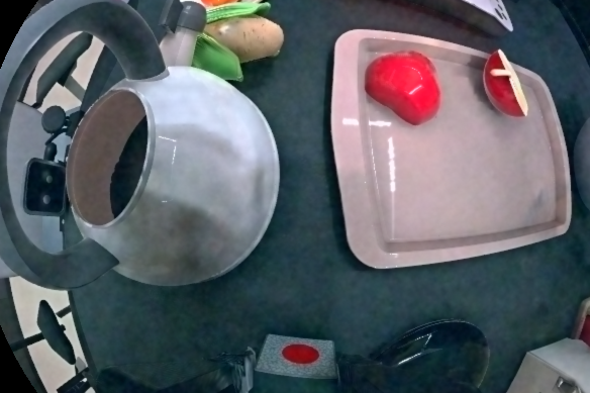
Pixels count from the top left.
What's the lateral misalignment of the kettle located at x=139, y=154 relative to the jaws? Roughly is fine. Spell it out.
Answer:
Left eleven centimetres.
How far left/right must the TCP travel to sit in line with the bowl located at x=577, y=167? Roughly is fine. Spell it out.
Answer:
Right twenty-seven centimetres.
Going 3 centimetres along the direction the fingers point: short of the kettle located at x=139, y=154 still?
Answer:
No.
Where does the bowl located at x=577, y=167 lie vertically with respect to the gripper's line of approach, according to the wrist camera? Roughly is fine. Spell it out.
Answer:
Up eleven centimetres.
